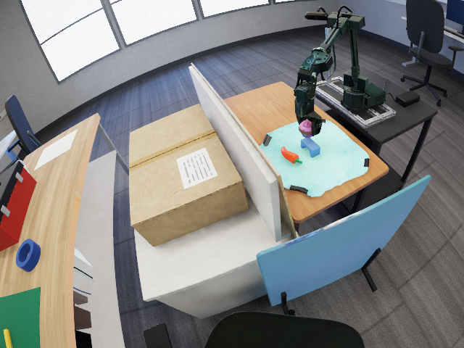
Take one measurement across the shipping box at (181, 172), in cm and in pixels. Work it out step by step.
Real size ≈ 32.7 cm
Edges: (129, 195), (227, 154)
Size in pixels = √((227 − 129)² + (195 − 154)²) = 106 px
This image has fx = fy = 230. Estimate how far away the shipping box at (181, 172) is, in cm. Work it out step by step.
Depth = focal length × real size / size in pixels = 230 × 32.7 / 106 = 71.0 cm
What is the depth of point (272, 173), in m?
0.433
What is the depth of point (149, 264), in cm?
62.5
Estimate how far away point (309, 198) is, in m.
0.545
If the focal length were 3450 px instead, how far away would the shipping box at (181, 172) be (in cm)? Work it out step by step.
Depth = focal length × real size / size in pixels = 3450 × 32.7 / 106 = 1064.3 cm
